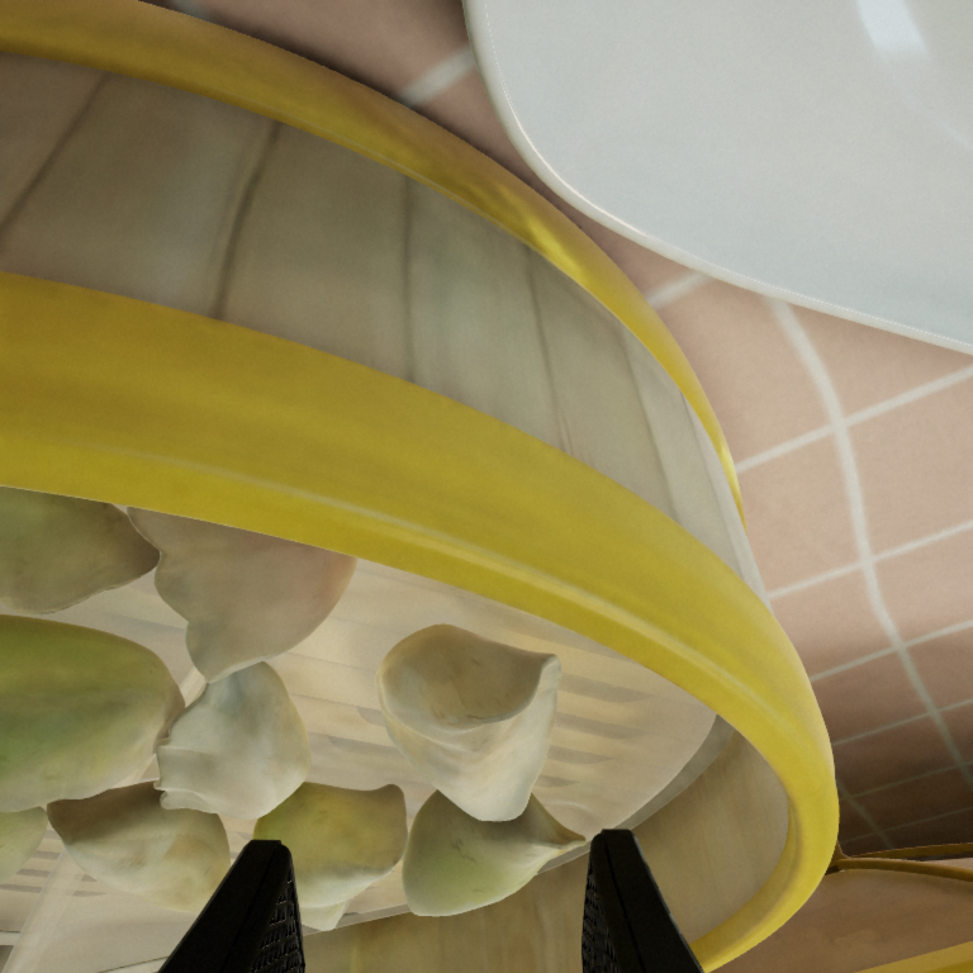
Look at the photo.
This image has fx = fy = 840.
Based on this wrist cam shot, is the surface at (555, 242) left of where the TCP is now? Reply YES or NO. NO
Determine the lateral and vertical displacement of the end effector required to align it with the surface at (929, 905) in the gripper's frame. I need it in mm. right 130 mm; down 101 mm
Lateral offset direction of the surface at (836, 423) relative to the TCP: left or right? right
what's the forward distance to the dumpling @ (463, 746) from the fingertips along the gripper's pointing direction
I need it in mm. roughly 12 mm
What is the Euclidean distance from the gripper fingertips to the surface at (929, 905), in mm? roughly 182 mm
